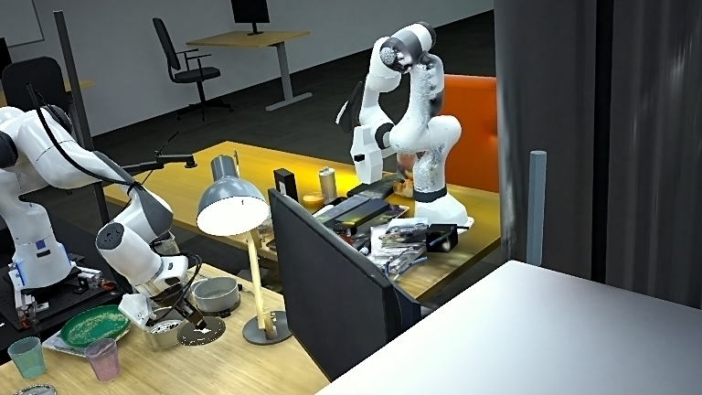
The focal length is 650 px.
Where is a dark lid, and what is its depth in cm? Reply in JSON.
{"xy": [213, 326], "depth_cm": 162.9}
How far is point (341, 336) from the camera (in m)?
1.156
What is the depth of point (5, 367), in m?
1.710
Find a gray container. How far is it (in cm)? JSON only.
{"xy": [225, 284], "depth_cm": 190.7}
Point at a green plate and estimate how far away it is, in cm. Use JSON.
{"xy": [96, 331], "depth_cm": 176.7}
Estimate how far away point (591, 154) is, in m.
1.016
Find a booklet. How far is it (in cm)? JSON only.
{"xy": [403, 226], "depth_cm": 225.7}
